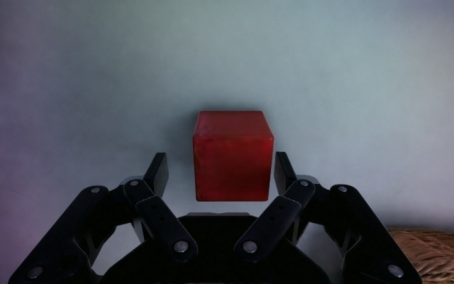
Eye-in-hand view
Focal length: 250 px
Query: How far to go forward till I'm level with the spot at pixel (420,193)?
Result: 2.3 cm
Query: how far left or right do the fingers have to go to be in line with the spot at pixel (253,210)
Result: right: 3.0 cm
Query: How far off is the spot at pixel (413,139) from the hand's fingertips?
Result: 16.1 cm
Query: Need the vertical delta between the gripper's pointing axis and the spot at pixel (420,193) in end-effector coordinates.
Result: down: 5.0 cm
Query: Compared with the jaws, is the spot at pixel (420,193) on the left or the right?
Result: right
Query: How far does the hand have to reach forward to get level with the spot at pixel (253,210)?
Result: 2.1 cm
Query: From the gripper's perspective, how far above or below its aim is the spot at pixel (253,210)?
Result: down: 6.9 cm
